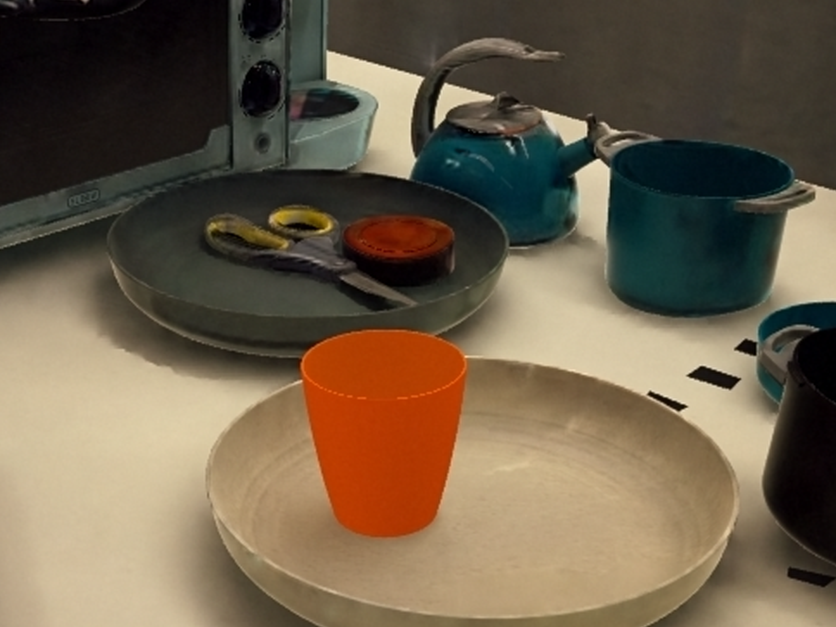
(1) Tell me how wide the orange cup at (406, 434) is. [metres]
Solution: Roughly 0.068 metres.
(2) How far apart are the teal pot at (667, 232) and the orange cup at (406, 434) in real space, point to point? [metres]
Solution: Roughly 0.332 metres.
(3) Depth estimate for the beige plate at (538, 553), please. [metres]
Solution: Roughly 0.840 metres.
(4) Actual length of the orange cup at (406, 434), please. [metres]
Solution: Roughly 0.101 metres.
(5) Estimate how far the beige plate at (538, 553) lies from the teal kettle at (455, 163) in the physical scene. [metres]
Solution: Roughly 0.420 metres.
